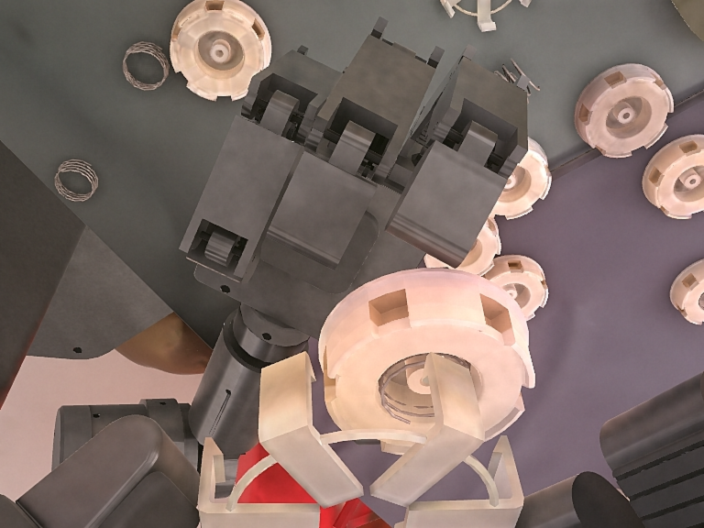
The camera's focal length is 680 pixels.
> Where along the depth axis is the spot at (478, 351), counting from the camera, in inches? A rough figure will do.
Approx. 7 in
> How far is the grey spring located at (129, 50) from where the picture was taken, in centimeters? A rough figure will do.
Approx. 43 cm
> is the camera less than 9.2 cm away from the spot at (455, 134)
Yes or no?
No
